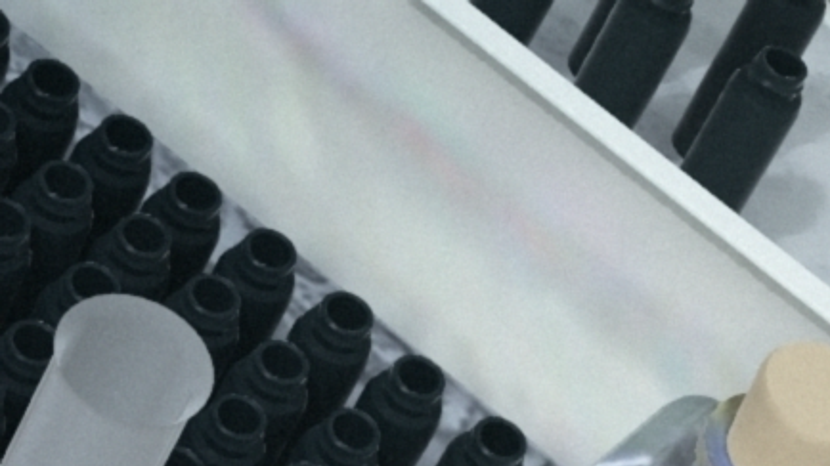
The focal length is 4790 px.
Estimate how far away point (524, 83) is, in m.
1.068
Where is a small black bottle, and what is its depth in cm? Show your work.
Pixel: (760, 127)
Edge pixels: (715, 103), (783, 143)
Span in pixels = sqrt((783 - 715)**2 + (143 - 103)**2) = 79 px
True span ~ 1.9 cm
Depth = focal length * true span / span in pixels = 4790 * 1.9 / 79 = 115.2 cm
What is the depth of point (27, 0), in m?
1.131
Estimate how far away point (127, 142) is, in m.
1.075
